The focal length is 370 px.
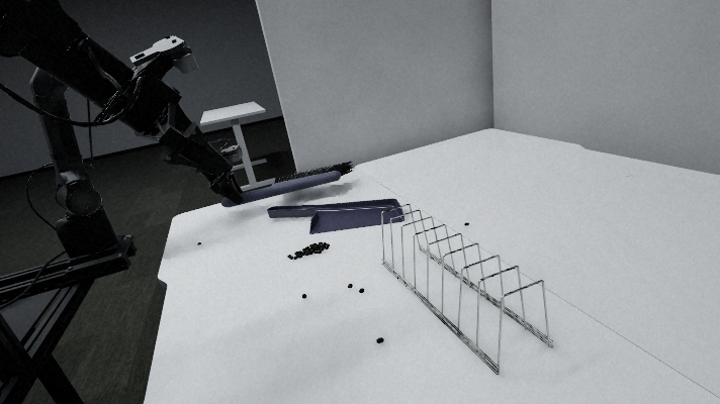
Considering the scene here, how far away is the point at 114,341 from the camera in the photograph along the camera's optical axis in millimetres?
1814

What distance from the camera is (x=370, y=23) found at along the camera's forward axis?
1.19 meters

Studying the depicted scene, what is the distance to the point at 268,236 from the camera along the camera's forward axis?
0.88m

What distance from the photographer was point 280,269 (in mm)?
732

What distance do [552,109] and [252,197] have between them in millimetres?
978

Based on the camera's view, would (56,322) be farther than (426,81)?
No

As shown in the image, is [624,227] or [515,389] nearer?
[515,389]

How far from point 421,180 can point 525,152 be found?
0.36 metres

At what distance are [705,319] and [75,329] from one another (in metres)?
2.53

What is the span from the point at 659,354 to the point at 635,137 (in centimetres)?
75.7

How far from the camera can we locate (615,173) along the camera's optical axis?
35.09 inches

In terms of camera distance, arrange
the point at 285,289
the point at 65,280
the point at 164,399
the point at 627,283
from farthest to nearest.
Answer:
the point at 65,280
the point at 285,289
the point at 627,283
the point at 164,399

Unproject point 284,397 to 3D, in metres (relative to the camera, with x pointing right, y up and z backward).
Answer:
(-0.092, -0.239, -0.447)

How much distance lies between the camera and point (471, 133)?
4.744 ft

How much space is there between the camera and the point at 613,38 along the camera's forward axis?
96.0 centimetres

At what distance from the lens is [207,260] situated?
82.0 cm

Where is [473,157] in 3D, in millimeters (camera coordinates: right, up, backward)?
(362, 143, -1180)
